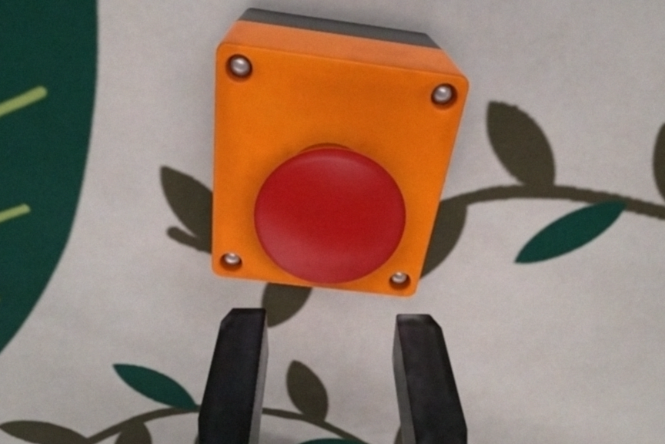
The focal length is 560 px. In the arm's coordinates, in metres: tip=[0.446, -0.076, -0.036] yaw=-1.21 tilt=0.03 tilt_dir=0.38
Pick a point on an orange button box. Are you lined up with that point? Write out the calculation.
Orange button box: at (375, 163)
Going straight down, the gripper lands at: (326, 277)
Offset right in the image ≈ 0.013 m
Offset up in the image ≈ 0.035 m
Image right, in the arm's axes = (cos(yaw), sin(yaw)) = (cos(-1.21), sin(-1.21)) = (0.353, -0.936)
Image up, in the arm's axes = (-sin(yaw), cos(yaw)) = (0.936, 0.353)
Move = offset right × image right + offset up × image up = 0.013 × (0.353, -0.936) + 0.035 × (0.936, 0.353) = (0.037, 0.000) m
Goal = tip + move = (0.446, -0.076) + (0.037, 0.000) = (0.483, -0.076) m
Distance to move = √(0.037² + 0.000²) = 0.037 m
Lined up (within 0.02 m)? 0.037 ≥ 0.02, so no
